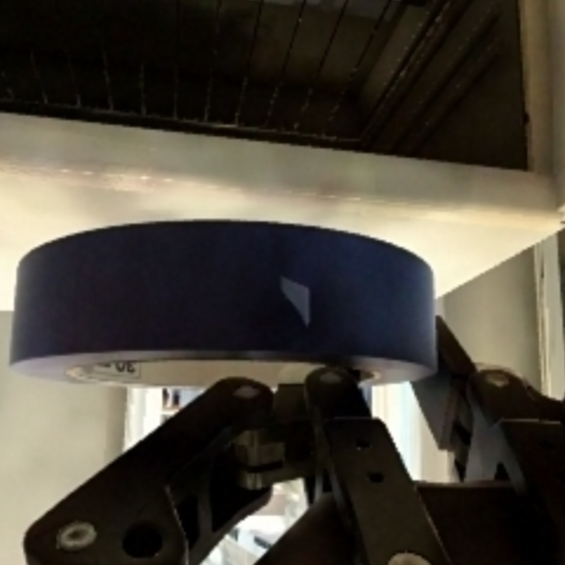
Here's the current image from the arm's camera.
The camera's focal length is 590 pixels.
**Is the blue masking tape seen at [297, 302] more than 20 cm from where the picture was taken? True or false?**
False.

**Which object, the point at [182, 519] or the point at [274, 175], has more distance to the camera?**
point at [274, 175]

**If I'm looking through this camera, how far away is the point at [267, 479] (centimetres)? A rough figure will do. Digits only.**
12

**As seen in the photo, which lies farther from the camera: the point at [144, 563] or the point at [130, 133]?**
point at [130, 133]

